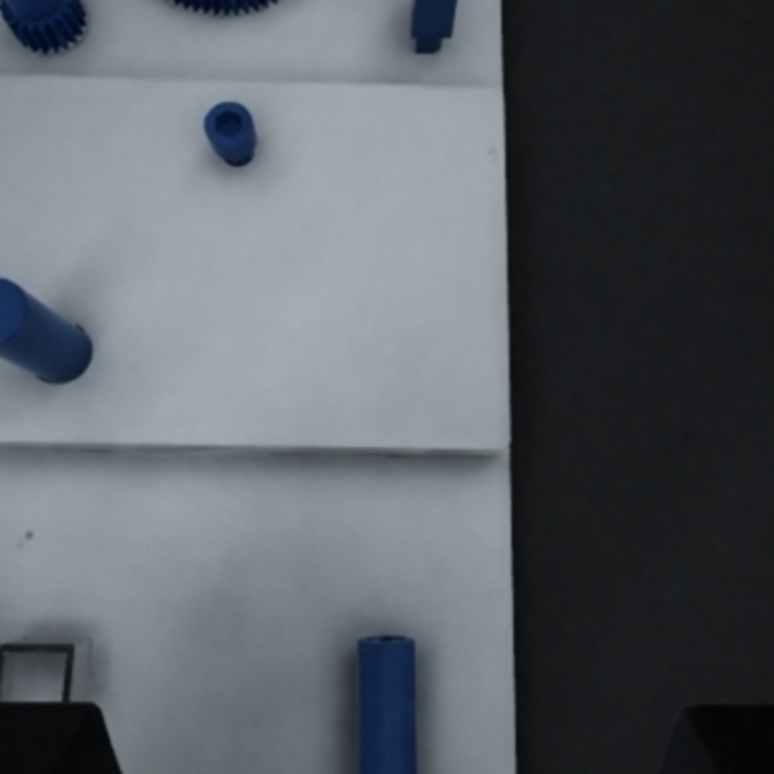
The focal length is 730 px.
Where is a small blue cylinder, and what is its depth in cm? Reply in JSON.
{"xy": [225, 129], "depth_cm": 19.4}
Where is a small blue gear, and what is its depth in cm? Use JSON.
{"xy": [35, 11], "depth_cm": 21.0}
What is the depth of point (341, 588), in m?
0.194
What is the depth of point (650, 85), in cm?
23.4
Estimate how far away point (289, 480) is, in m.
0.200
